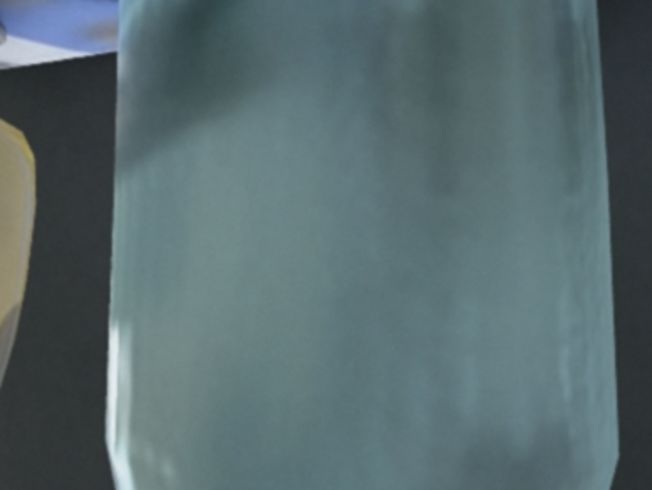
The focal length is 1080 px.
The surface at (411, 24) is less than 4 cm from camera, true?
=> No.
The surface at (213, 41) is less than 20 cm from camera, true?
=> Yes.
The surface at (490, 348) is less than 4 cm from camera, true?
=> No.
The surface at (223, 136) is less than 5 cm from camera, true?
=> No.
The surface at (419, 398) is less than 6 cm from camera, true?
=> No.
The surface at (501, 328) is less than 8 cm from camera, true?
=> No.
